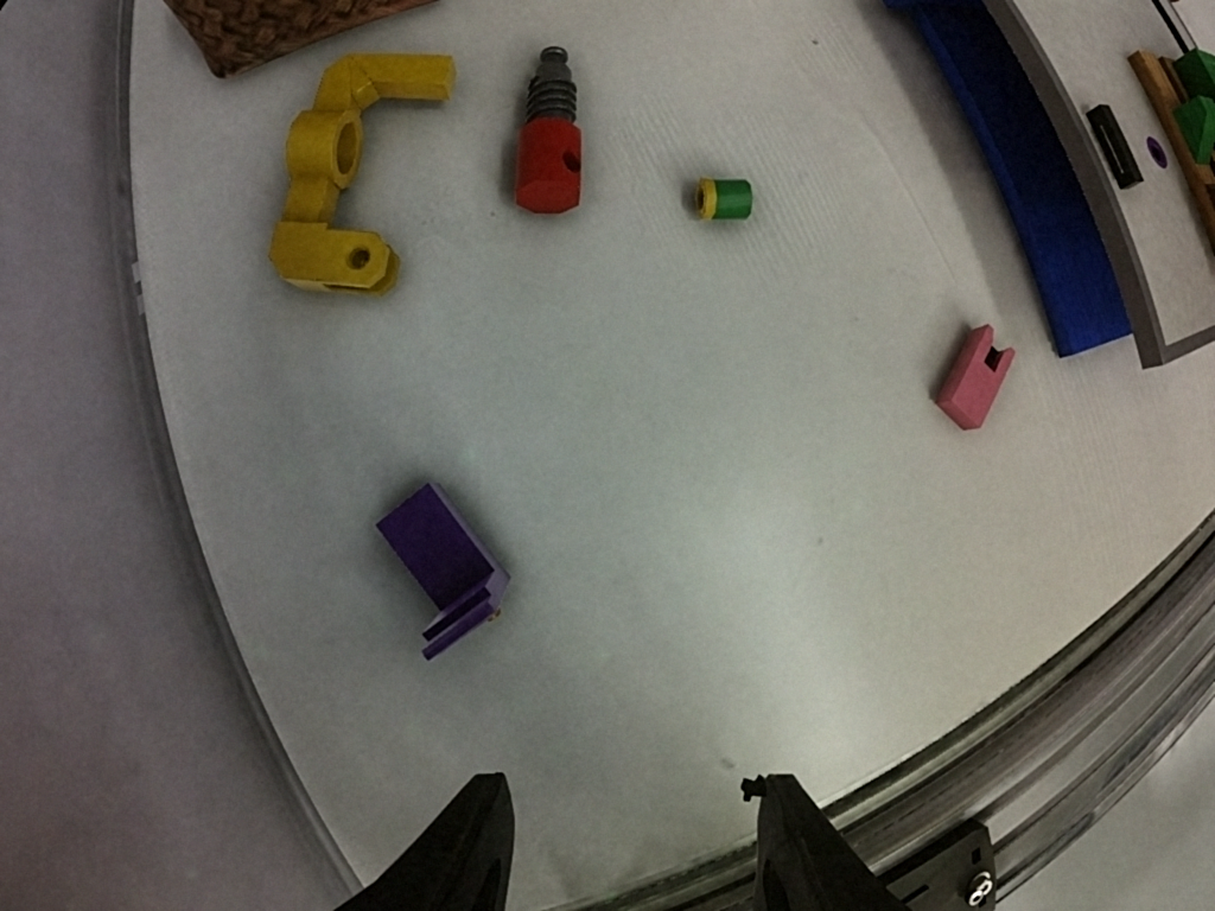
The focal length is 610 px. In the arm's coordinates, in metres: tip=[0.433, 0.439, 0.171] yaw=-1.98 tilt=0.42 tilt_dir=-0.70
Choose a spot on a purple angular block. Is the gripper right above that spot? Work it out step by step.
Purple angular block: pixel (466, 574)
Going straight down, the gripper lands at: (582, 628)
Offset right in the image ≈ -0.039 m
Offset up in the image ≈ 0.023 m
Image right, in the arm's axes = (cos(yaw), sin(yaw)) = (cos(-1.98), sin(-1.98)) = (-0.398, -0.917)
Image up, in the arm's axes = (-sin(yaw), cos(yaw)) = (0.917, -0.398)
Move = offset right × image right + offset up × image up = -0.039 × (-0.398, -0.917) + 0.023 × (0.917, -0.398) = (0.037, 0.027) m
Goal = tip + move = (0.433, 0.439) + (0.037, 0.027) = (0.470, 0.466) m
Distance to move = √(0.037² + 0.027²) = 0.046 m
Lined up (within 0.02 m)? 0.046 ≥ 0.02, so no
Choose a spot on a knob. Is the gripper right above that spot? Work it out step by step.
Knob: pixel (731, 190)
Going straight down, the gripper lands at: (582, 628)
Offset right in the image ≈ 0.055 m
Offset up in the image ≈ 0.167 m
Image right, in the arm's axes = (cos(yaw), sin(yaw)) = (cos(-1.98), sin(-1.98)) = (-0.398, -0.917)
Image up, in the arm's axes = (-sin(yaw), cos(yaw)) = (0.917, -0.398)
Move = offset right × image right + offset up × image up = 0.055 × (-0.398, -0.917) + 0.167 × (0.917, -0.398) = (0.131, -0.117) m
Goal = tip + move = (0.433, 0.439) + (0.131, -0.117) = (0.564, 0.322) m
Distance to move = √(0.131² + (-0.117)²) = 0.176 m
Lined up (within 0.02 m)? 0.176 ≥ 0.02, so no
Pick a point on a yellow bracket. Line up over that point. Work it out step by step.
Yellow bracket: pixel (317, 259)
Going straight down, the gripper lands at: (582, 628)
Offset right in the image ≈ -0.098 m
Offset up in the image ≈ 0.133 m
Image right, in the arm's axes = (cos(yaw), sin(yaw)) = (cos(-1.98), sin(-1.98)) = (-0.398, -0.917)
Image up, in the arm's axes = (-sin(yaw), cos(yaw)) = (0.917, -0.398)
Move = offset right × image right + offset up × image up = -0.098 × (-0.398, -0.917) + 0.133 × (0.917, -0.398) = (0.161, 0.037) m
Goal = tip + move = (0.433, 0.439) + (0.161, 0.037) = (0.594, 0.476) m
Distance to move = √(0.161² + 0.037²) = 0.165 m
Already lined up (within 0.02 m)? 0.165 ≥ 0.02, so no
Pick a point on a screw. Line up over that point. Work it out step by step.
Screw: pixel (561, 163)
Going straight down, the gripper lands at: (582, 628)
Offset right in the image ≈ -0.011 m
Offset up in the image ≈ 0.169 m
Image right, in the arm's axes = (cos(yaw), sin(yaw)) = (cos(-1.98), sin(-1.98)) = (-0.398, -0.917)
Image up, in the arm's axes = (-sin(yaw), cos(yaw)) = (0.917, -0.398)
Move = offset right × image right + offset up × image up = -0.011 × (-0.398, -0.917) + 0.169 × (0.917, -0.398) = (0.159, -0.057) m
Goal = tip + move = (0.433, 0.439) + (0.159, -0.057) = (0.592, 0.382) m
Distance to move = √(0.159² + (-0.057)²) = 0.169 m
Already lined up (within 0.02 m)? 0.169 ≥ 0.02, so no
